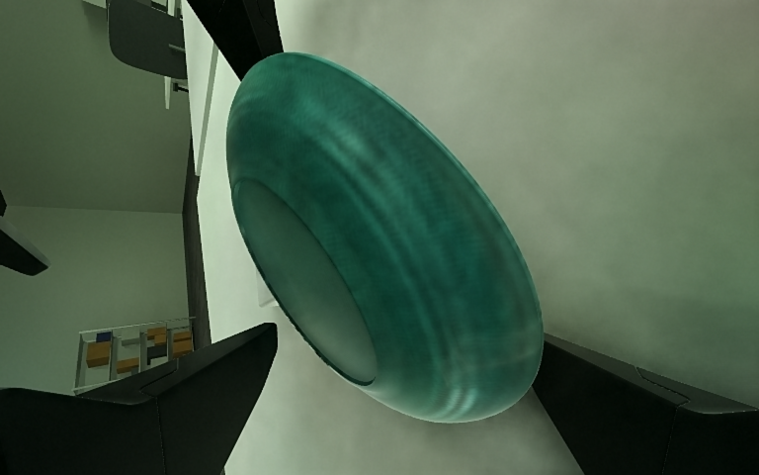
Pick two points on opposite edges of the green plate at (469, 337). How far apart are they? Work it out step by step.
Physical size ≈ 14.0 cm
Opposite edges: (248, 71), (502, 411)
Apparent size = sqrt((502 - 248)^2 + (411 - 71)^2) = 424 px
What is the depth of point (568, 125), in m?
0.103
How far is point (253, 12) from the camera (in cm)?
10.5
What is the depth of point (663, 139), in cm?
8.4
